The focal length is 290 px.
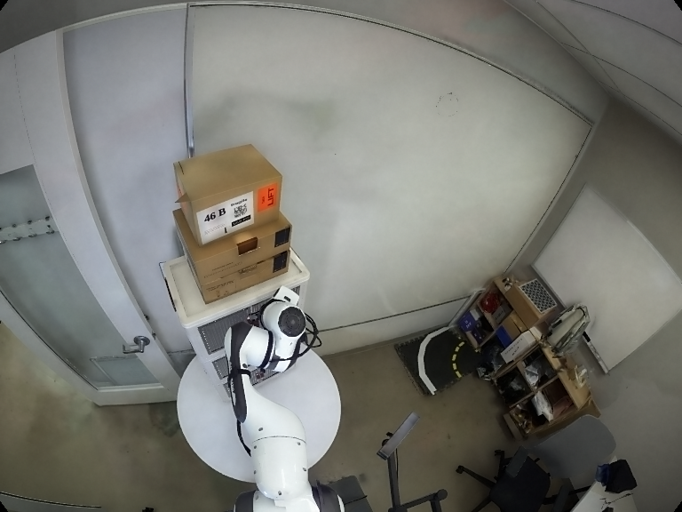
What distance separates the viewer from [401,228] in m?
1.479

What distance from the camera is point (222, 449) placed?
1.148 metres

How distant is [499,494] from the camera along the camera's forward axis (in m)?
1.238

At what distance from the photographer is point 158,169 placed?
0.830 metres

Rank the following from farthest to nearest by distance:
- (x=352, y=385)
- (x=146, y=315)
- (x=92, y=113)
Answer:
(x=352, y=385) → (x=146, y=315) → (x=92, y=113)

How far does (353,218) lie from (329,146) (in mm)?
394

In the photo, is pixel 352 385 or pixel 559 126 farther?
pixel 352 385

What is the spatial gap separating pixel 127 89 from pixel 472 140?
4.605 ft

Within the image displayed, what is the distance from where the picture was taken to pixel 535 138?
1.309 metres

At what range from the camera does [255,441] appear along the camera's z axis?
1.464ft

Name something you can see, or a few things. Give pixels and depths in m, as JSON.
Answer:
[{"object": "office chair", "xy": [504, 495], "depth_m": 1.226}, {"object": "cardboard box", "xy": [249, 198], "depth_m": 0.734}]

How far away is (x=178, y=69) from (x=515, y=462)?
2544 mm

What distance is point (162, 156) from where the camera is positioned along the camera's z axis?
0.806 meters

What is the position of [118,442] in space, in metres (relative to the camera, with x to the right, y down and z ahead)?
(-1.712, 1.432, 1.426)

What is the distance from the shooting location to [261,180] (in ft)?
2.375

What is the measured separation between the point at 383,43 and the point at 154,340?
1667mm

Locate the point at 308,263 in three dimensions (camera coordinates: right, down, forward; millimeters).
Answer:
(-162, 38, 1436)

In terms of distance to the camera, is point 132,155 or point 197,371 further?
point 197,371
